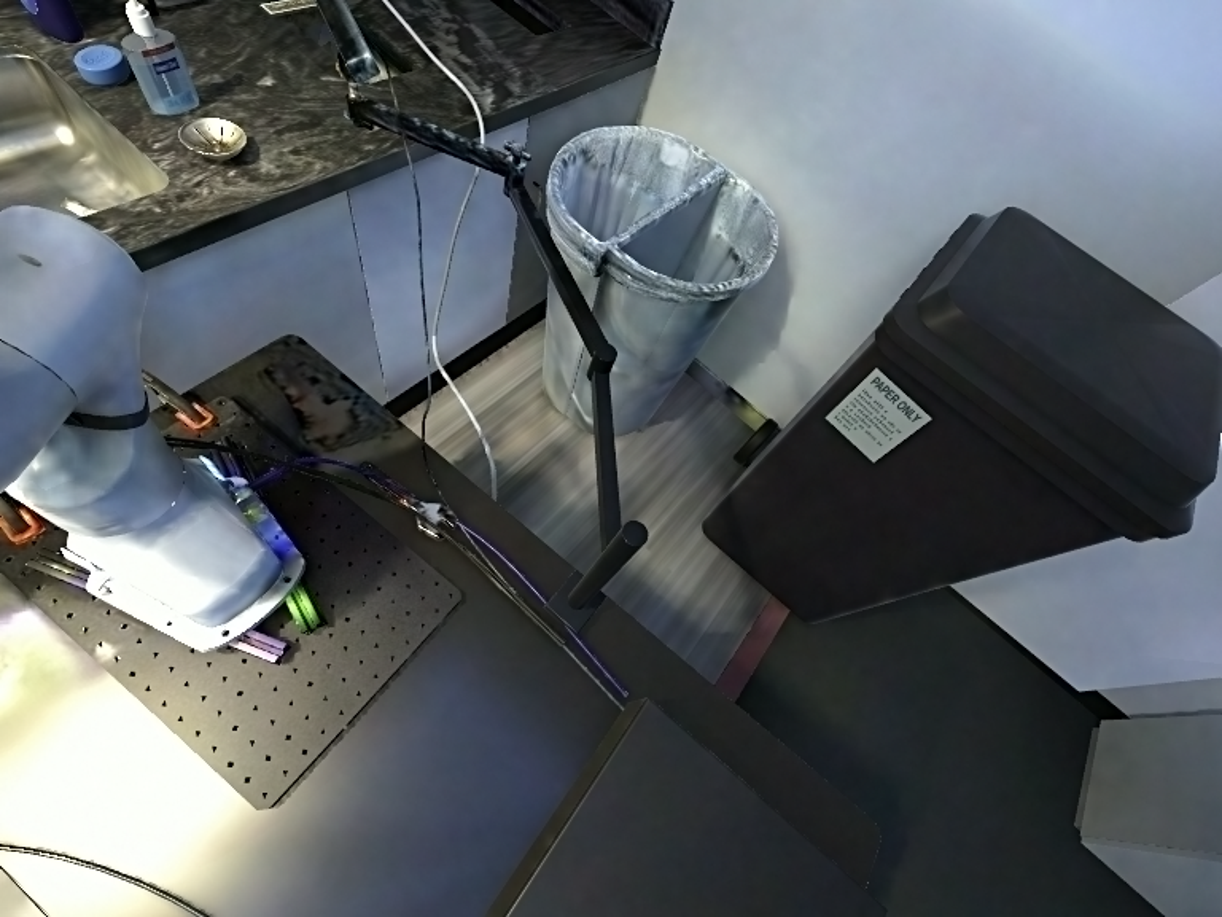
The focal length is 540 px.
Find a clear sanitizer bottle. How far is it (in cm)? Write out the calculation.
Position in the image: (171, 72)
Opposite edges: (138, 81), (184, 61)
Apparent span = √((184 - 138)² + (81 - 61)²) = 50 px
Actual span ≈ 7.4 cm
Distance from the camera = focal length · actual span / apparent span = 540 · 7.4 / 50 = 79.9 cm
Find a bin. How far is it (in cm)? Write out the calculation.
Position in the image: (1057, 409)
Opposite edges: (857, 348), (1084, 547)
Apparent span = √((1084 - 857)² + (547 - 348)²) = 302 px
Actual span ≈ 52.8 cm
Distance from the camera = focal length · actual span / apparent span = 540 · 52.8 / 302 = 94.4 cm
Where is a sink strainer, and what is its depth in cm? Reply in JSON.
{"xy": [209, 137], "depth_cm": 87.5}
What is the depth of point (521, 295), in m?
1.743
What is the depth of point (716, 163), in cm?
143.4
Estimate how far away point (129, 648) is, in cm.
61.6
